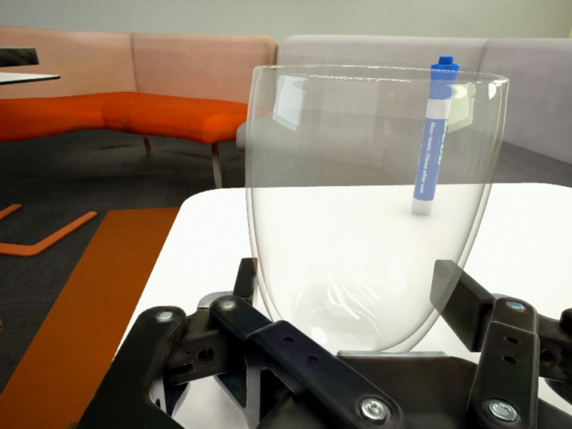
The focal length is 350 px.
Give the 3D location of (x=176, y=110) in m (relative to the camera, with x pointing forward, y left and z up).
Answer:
(1.675, 0.524, 0.496)

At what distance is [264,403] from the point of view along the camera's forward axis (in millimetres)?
94

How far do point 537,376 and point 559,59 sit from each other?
1610mm

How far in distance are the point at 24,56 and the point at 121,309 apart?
0.910 metres

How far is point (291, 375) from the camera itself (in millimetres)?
79

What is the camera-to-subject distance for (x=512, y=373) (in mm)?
79

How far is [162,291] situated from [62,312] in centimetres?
110.7

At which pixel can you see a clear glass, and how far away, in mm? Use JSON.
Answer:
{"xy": [380, 214], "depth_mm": 94}

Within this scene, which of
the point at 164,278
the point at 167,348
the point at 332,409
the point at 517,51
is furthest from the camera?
the point at 517,51

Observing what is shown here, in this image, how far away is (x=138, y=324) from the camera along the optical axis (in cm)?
10.0

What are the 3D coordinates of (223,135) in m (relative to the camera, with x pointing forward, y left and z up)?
(1.719, 0.308, 0.389)

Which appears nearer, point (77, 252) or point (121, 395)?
point (121, 395)

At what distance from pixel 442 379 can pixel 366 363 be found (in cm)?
1.8

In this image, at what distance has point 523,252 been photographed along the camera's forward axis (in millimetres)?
242

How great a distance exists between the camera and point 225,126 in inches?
67.41

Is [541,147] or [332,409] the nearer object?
[332,409]

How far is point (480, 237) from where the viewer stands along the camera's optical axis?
26.0 centimetres

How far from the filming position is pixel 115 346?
0.960 meters
